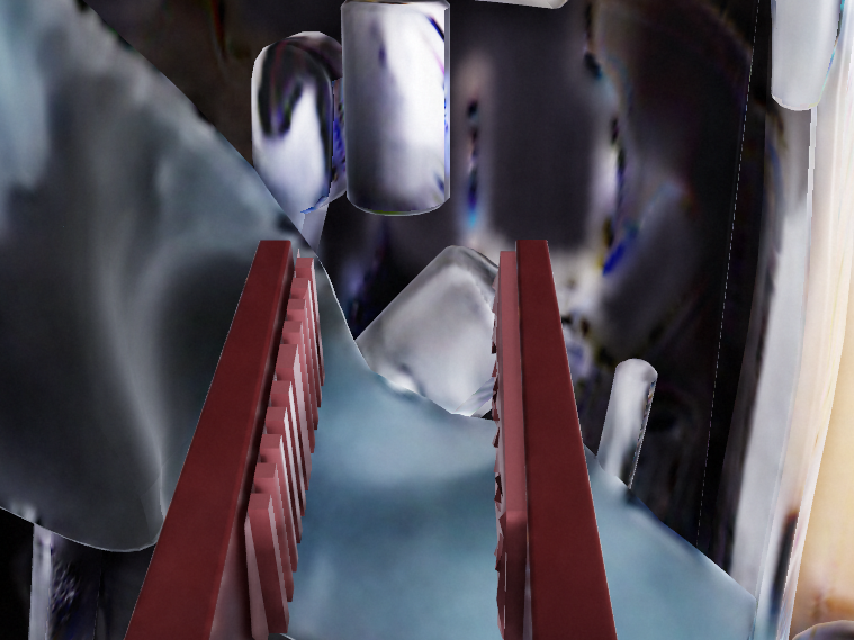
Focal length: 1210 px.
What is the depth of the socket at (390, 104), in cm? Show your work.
Real span ~ 1.7 cm
Edges: (344, 104), (449, 104)
Span in the image = 449 - 344 = 105 px
Distance = focal length * real span / span in the image = 1210 * 1.7 / 105 = 19.6 cm
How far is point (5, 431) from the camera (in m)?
0.27
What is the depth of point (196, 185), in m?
0.21
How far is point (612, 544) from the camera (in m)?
0.19
